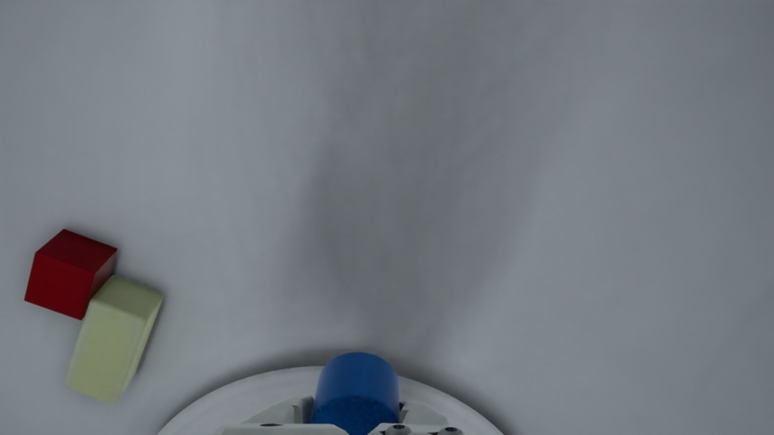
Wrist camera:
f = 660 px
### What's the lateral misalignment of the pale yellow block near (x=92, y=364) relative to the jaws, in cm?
left by 9.6

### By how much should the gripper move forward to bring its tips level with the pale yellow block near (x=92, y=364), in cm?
3.2

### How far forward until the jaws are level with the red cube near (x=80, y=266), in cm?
2.1

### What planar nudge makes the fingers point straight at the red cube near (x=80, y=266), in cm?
left by 9.4 and up by 4.1

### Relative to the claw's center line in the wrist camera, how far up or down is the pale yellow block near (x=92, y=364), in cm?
up by 0.4

